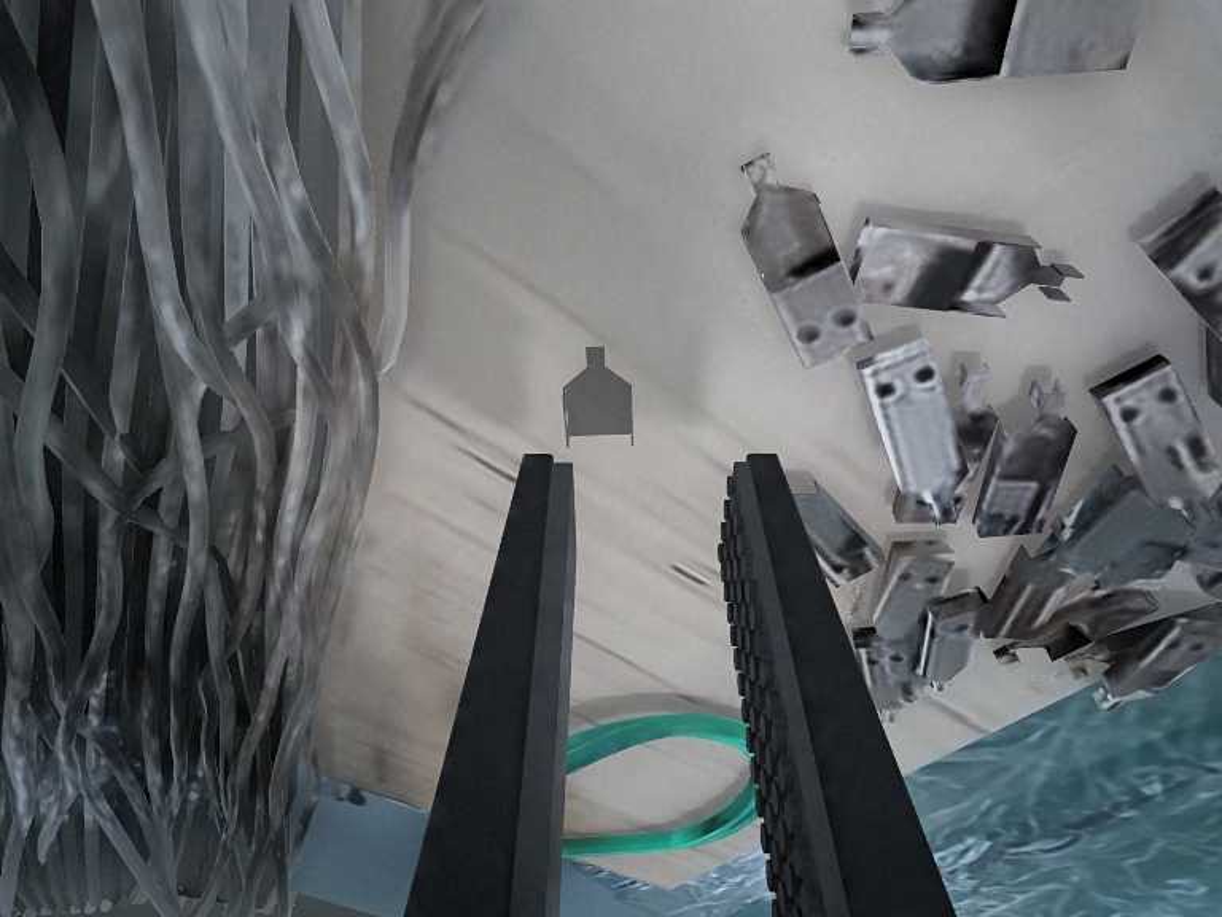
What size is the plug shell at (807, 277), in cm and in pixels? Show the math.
Real span ≈ 3.5 cm
Opposite edges: (754, 159), (841, 354)
Span in the image = √((841 - 754)² + (354 - 159)²) = 214 px
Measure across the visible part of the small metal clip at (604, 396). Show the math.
Real span ≈ 1.2 cm
Opposite edges: (561, 398), (631, 395)
Span in the image = √((631 - 561)² + (398 - 395)²) = 70 px
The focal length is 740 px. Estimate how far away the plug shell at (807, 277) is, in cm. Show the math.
Depth = focal length × real span / span in the image = 740 × 3.5 / 214 = 12.1 cm
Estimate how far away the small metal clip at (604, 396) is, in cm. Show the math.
Depth = focal length × real span / span in the image = 740 × 1.2 / 70 = 12.7 cm
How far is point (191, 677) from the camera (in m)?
0.178
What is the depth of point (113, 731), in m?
0.179
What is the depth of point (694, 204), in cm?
11.3
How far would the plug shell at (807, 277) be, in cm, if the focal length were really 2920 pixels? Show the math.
Depth = focal length × real span / span in the image = 2920 × 3.5 / 214 = 47.8 cm
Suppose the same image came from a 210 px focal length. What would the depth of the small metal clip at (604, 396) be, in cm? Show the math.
Depth = focal length × real span / span in the image = 210 × 1.2 / 70 = 3.6 cm
